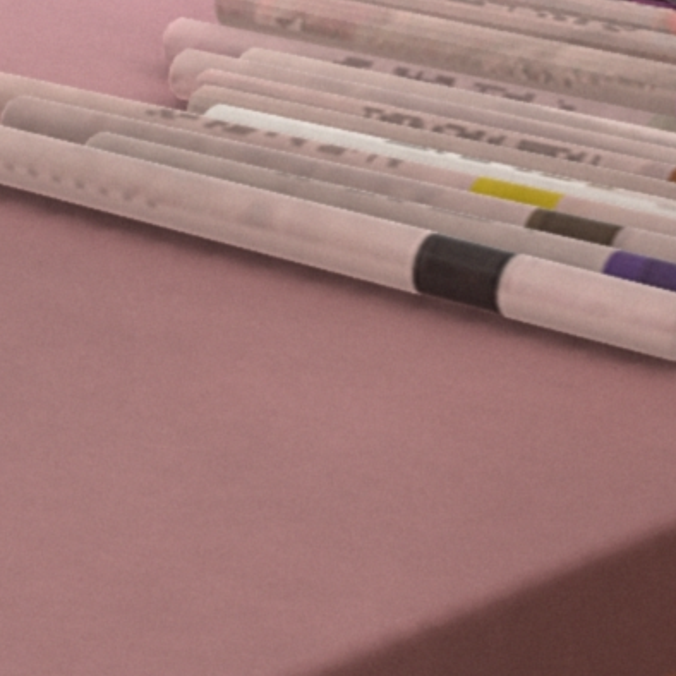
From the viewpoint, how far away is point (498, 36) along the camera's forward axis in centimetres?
68.5

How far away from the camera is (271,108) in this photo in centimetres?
65.5

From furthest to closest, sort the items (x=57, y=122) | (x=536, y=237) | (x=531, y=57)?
(x=531, y=57) → (x=57, y=122) → (x=536, y=237)

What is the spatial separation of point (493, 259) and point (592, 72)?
0.347ft

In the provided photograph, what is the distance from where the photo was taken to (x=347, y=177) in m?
0.615

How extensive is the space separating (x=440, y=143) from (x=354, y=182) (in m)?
0.031

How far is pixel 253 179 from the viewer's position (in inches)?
24.02

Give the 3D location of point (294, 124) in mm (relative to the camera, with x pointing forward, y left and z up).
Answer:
(643, 7, 33)

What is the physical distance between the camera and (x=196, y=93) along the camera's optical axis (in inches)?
26.02

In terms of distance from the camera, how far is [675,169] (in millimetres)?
636

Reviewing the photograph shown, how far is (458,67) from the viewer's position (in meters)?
0.688

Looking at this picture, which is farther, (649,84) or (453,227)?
(649,84)

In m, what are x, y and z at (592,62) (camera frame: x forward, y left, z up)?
(0.676, -0.041, 0.045)

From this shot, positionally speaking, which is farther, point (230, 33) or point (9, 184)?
point (230, 33)

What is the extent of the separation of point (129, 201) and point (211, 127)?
0.034m

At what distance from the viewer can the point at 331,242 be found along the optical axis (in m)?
0.589

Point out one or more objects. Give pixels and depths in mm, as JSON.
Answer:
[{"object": "thin white marker", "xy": [608, 78], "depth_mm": 674}]

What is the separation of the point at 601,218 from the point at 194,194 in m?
0.059
